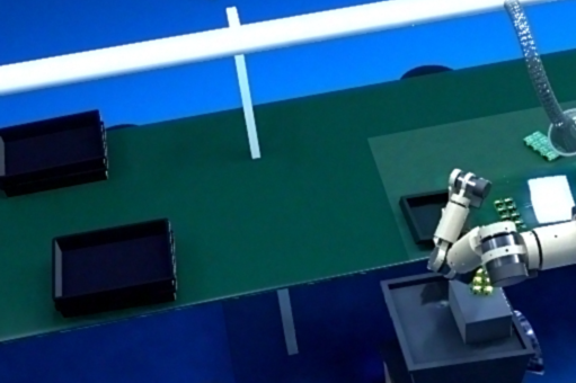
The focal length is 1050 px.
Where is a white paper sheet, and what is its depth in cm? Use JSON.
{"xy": [559, 199], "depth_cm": 374.6}
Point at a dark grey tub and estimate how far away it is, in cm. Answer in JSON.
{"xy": [473, 350], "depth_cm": 341.7}
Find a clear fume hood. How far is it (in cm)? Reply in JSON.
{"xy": [560, 135], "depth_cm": 365.3}
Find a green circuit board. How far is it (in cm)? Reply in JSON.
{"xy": [504, 214], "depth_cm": 369.0}
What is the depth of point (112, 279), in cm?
353.1
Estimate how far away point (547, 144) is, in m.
3.929
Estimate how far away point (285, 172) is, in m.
3.933
